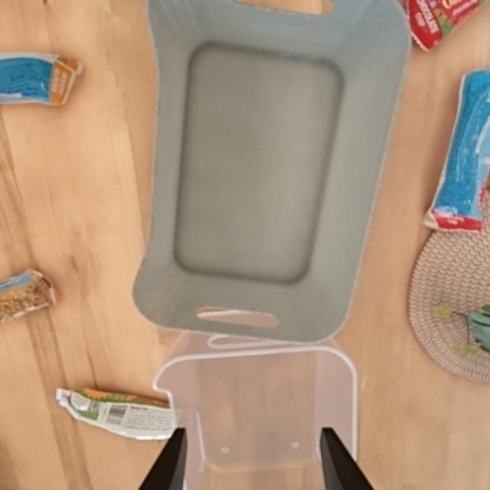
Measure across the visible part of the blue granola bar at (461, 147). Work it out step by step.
True size ~ 11.6 cm
Opposite edges: (452, 231), (471, 70)
Size in the image = sqrt((471 - 452)**2 + (231 - 70)**2) = 162 px
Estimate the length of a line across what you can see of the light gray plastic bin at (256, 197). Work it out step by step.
True size ~ 20.4 cm
Opposite edges: (263, 340), (279, 8)
Size in the image = sqrt((279 - 263)**2 + (340 - 8)**2) = 332 px
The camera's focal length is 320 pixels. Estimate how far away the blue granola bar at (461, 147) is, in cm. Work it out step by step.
Depth = focal length * true size / size in the image = 320 * 11.6 / 162 = 22.9 cm
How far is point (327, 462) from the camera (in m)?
0.095
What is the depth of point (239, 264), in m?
0.278
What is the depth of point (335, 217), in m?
0.233
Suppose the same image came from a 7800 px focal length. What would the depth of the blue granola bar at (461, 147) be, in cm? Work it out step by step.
Depth = focal length * true size / size in the image = 7800 * 11.6 / 162 = 558.5 cm
